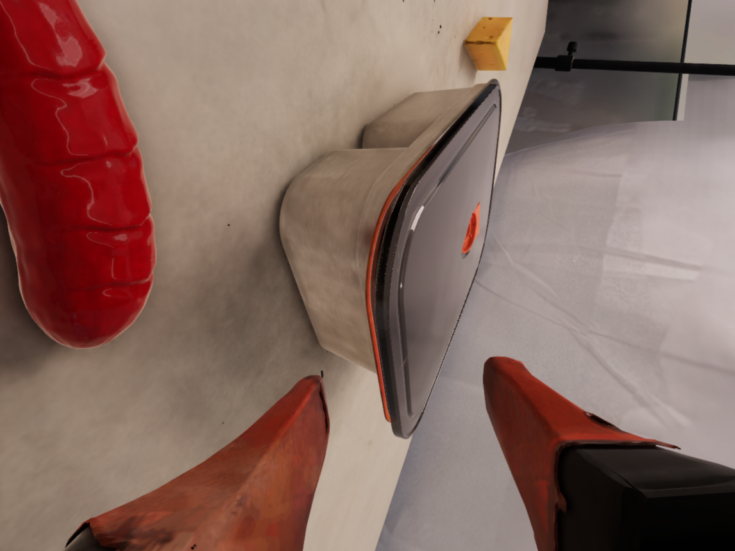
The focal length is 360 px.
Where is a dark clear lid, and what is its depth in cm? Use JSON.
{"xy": [413, 226], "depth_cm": 13.3}
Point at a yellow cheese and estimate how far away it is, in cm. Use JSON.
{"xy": [488, 53], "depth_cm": 37.2}
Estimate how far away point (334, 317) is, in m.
0.198
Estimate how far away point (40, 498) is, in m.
0.110
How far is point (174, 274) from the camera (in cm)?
13.3
